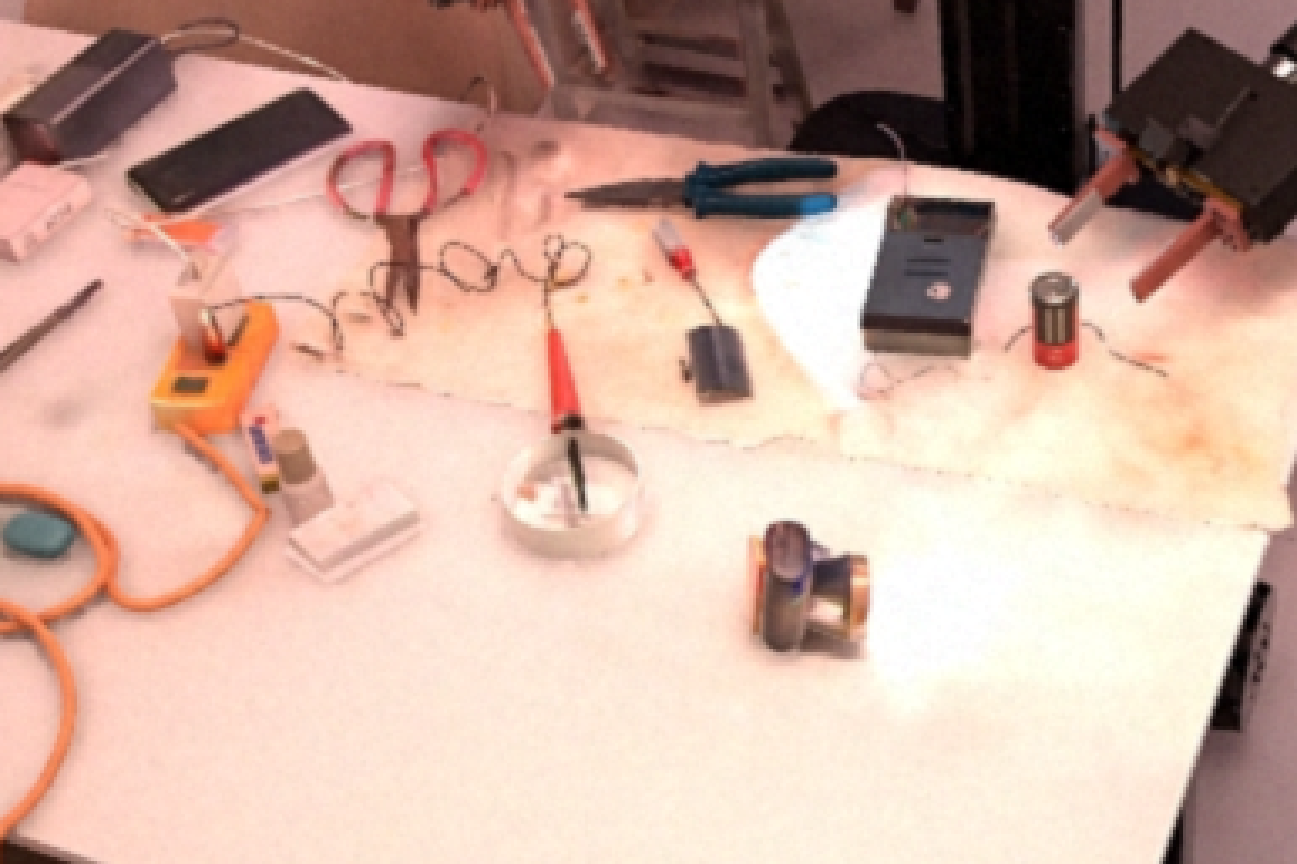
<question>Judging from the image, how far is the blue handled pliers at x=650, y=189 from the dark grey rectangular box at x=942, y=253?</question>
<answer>0.24 metres</answer>
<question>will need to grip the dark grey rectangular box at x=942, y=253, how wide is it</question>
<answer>0.08 metres</answer>
